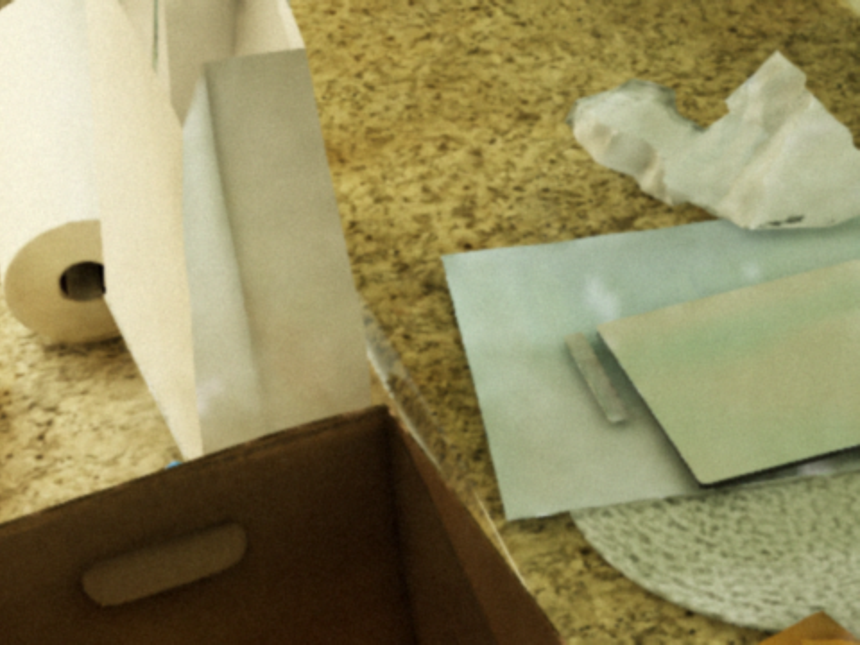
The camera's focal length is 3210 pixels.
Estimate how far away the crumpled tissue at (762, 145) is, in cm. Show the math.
Physical size ≈ 17.4 cm
Opposite edges: (624, 173), (849, 129)
Size in pixels = √((849 − 624)² + (173 − 129)²) = 229 px
Depth = focal length × physical size / size in pixels = 3210 × 17.4 / 229 = 243.9 cm
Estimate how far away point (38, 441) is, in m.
2.41
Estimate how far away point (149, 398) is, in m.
2.44
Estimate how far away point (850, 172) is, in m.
2.30
